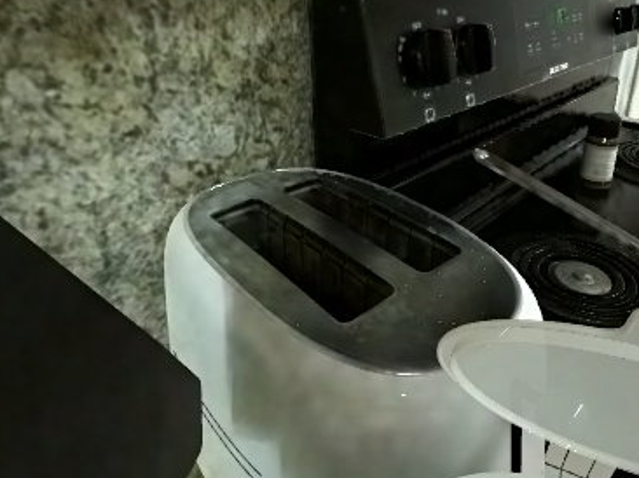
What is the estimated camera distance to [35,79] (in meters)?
0.298

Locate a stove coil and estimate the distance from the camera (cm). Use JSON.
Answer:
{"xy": [594, 286], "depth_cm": 43.4}

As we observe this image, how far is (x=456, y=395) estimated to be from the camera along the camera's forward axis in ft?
0.671

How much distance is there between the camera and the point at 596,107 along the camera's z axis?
2.588 feet

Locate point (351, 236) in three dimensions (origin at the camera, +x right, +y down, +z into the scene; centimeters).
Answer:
(2.3, -0.5, 29.3)

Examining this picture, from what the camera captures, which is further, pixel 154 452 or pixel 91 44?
pixel 91 44

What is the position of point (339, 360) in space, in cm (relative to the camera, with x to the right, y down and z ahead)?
(1.2, 5.0, 21.5)

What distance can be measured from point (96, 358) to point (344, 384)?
0.556ft

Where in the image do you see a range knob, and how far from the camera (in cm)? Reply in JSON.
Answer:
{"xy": [484, 58], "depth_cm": 41.9}

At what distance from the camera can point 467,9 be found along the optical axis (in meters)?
0.431

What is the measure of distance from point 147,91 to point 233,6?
0.315 ft

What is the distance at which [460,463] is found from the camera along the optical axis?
0.212 metres

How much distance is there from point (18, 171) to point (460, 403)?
296mm

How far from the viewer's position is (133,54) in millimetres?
326

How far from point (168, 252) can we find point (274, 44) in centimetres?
20.0

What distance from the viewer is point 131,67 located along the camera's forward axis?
329 millimetres

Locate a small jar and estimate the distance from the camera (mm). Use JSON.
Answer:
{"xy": [590, 177], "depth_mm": 619}

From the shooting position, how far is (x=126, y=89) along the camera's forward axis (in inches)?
13.13
